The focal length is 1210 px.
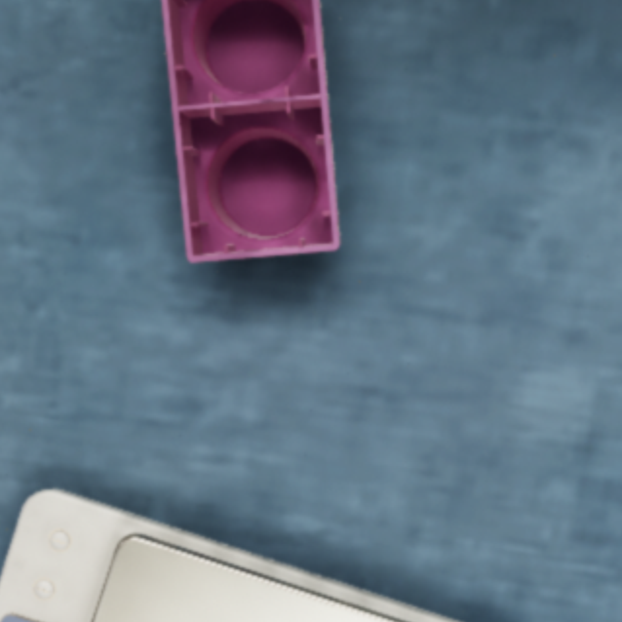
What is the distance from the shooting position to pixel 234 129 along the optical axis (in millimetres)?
263

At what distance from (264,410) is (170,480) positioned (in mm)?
28

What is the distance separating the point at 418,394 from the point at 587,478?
0.046 m

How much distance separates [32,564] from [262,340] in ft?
0.245

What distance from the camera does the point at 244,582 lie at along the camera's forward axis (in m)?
0.273

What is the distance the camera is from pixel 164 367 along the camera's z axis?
0.287 metres

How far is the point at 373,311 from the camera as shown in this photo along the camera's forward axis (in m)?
0.284

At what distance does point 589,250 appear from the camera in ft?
0.925

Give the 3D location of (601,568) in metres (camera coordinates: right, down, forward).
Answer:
(0.070, 0.062, 0.287)

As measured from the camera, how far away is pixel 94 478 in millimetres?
289

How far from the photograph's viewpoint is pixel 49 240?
0.286 meters

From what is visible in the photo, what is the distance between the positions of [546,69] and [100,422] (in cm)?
13.3

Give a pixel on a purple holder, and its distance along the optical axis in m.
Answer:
(258,24), 0.279 m

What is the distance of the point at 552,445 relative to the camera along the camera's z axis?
28.5cm

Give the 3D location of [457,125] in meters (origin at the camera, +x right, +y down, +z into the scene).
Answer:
(0.034, -0.043, 0.281)
